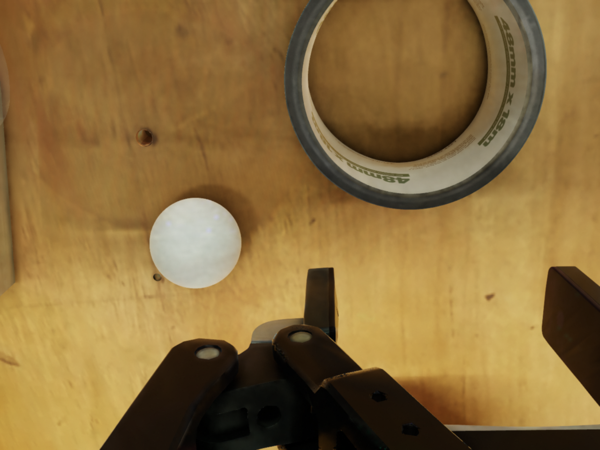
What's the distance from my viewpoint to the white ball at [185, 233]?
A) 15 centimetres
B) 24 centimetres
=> B
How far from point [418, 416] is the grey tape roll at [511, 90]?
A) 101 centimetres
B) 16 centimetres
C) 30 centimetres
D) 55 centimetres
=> B
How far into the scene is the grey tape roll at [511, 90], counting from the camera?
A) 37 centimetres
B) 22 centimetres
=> B
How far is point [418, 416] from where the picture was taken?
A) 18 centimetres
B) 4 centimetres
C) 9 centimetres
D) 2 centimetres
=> C
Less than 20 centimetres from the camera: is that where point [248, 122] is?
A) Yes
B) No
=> B
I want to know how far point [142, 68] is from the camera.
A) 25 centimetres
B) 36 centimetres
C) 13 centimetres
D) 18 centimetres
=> A
